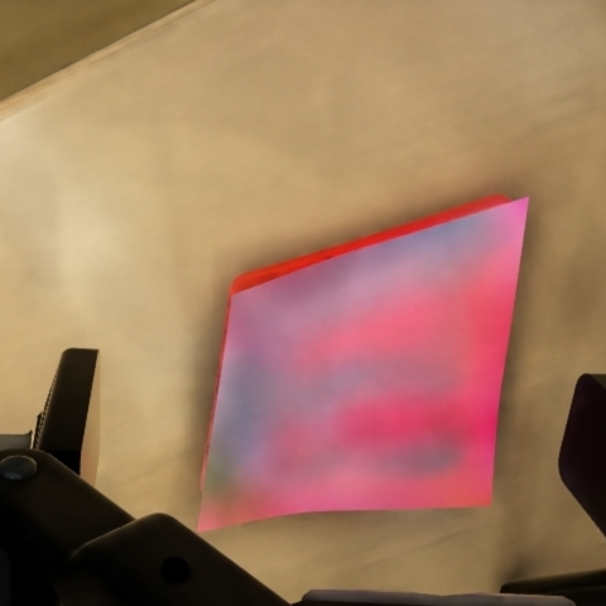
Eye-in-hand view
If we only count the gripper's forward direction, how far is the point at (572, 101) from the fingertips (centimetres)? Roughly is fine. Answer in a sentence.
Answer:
The forward distance from the fingertips along the gripper's pointing direction to the point at (572, 101) is 2cm.
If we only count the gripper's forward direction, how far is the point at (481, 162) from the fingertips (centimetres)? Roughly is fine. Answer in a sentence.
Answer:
The forward distance from the fingertips along the gripper's pointing direction to the point at (481, 162) is 2cm.
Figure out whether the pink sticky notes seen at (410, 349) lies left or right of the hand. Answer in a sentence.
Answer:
To center on the pink sticky notes seen at (410, 349), the arm must translate right.
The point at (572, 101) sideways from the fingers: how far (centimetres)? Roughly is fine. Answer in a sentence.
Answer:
To line the gripper up with the point at (572, 101), it needs to move 5cm to the right.
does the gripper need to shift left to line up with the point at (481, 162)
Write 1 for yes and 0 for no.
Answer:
0
